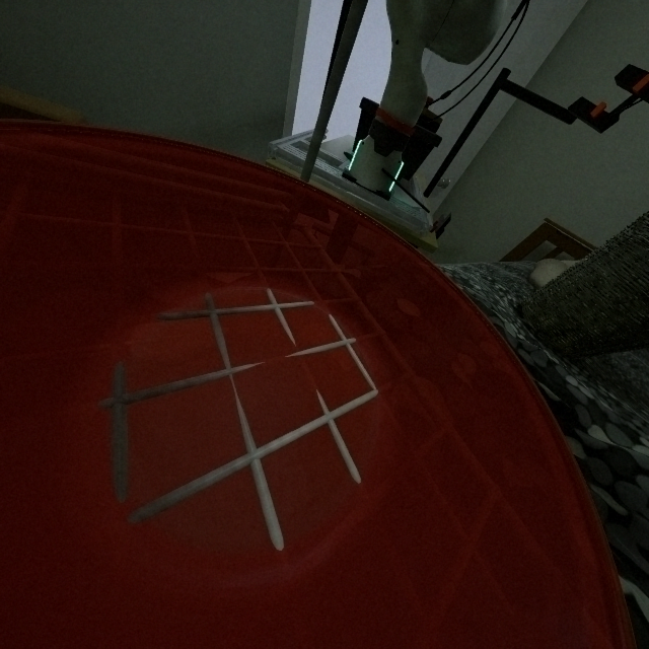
Operator: Is the separation between the red bowl at (109, 233) and the camera under 40 mm?
Robot: No
Operator: Please verify whether the lens is less than 19 mm from the white wire shelf rack at (151, 510).
Robot: No
Operator: Compute the depth of the wicker basket at (618, 266) in camera coordinates. Answer in millimetres.
Robot: 399 mm, roughly.
Operator: farther from camera: the spot at pixel (238, 74) or the spot at pixel (641, 591)?
Robot: The spot at pixel (238, 74) is further.
Operator: How far away does the spot at pixel (611, 549) sit from the point where this was shot, in millimetres?
Robot: 258 mm, roughly.
Operator: Find which of the spot at pixel (121, 58) and the spot at pixel (557, 67) lies farther from the camera.
Robot: The spot at pixel (557, 67), I'd say.
Operator: Quick one: depth of the spot at pixel (637, 526), in millimetres?
Robot: Roughly 280 mm from the viewpoint.
